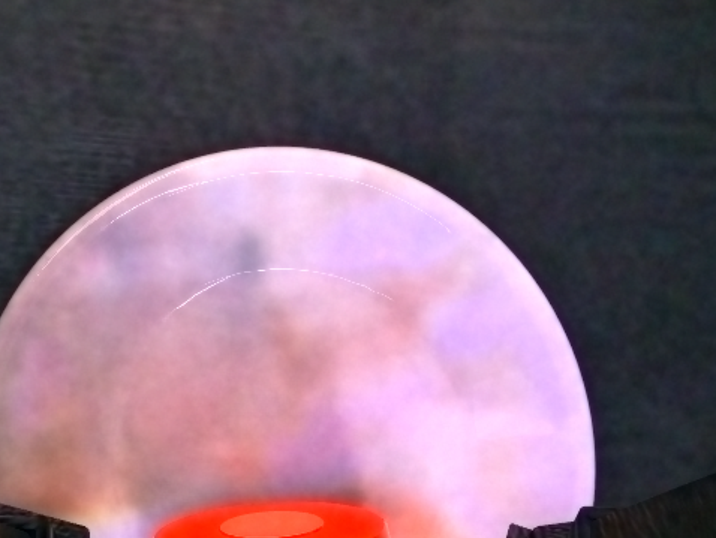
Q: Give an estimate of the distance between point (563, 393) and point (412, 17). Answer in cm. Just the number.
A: 7.5
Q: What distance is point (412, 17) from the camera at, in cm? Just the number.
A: 19.2
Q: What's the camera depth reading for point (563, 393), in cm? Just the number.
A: 16.7
